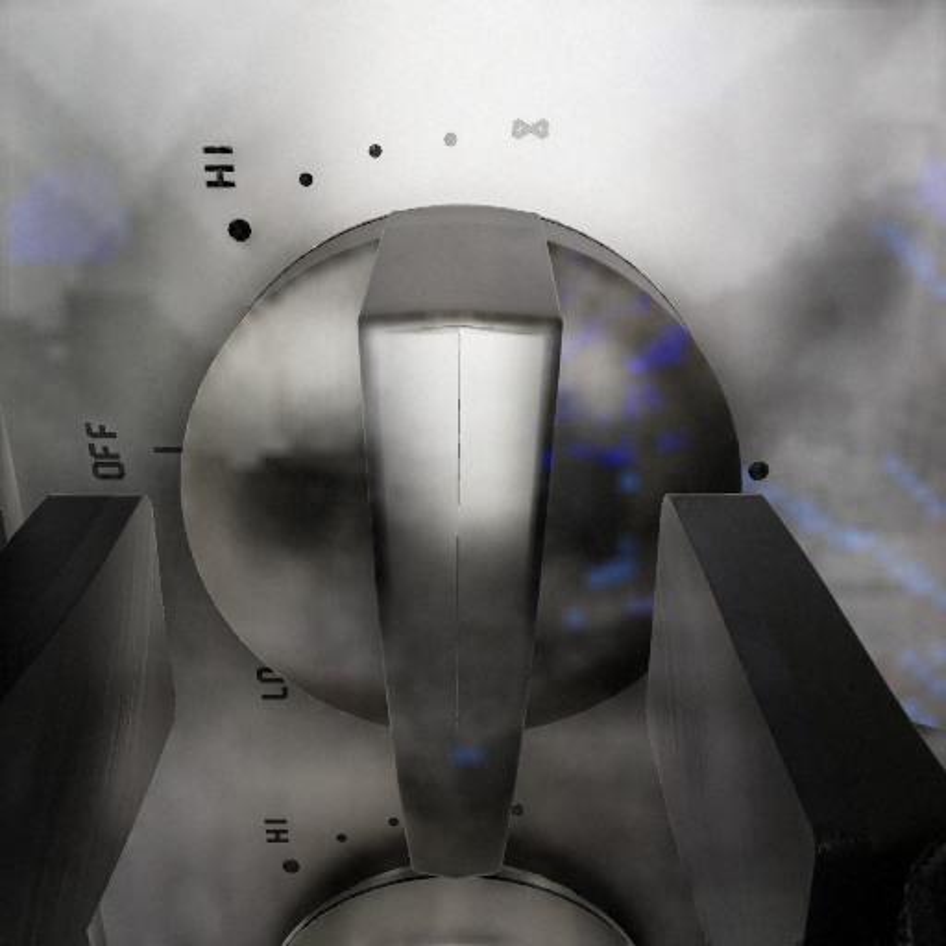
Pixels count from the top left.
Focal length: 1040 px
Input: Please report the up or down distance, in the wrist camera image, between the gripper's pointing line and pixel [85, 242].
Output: up by 0.9 in
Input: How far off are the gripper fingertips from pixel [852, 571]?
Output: approximately 2.1 in
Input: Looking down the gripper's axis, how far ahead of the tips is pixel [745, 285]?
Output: approximately 1.0 in
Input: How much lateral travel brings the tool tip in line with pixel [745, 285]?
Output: right by 1.2 in
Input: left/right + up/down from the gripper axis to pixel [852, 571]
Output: right by 1.8 in, then down by 0.5 in
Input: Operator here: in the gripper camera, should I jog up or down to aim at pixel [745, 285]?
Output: up
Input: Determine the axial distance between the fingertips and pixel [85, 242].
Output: approximately 1.0 in
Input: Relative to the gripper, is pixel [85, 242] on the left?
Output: yes
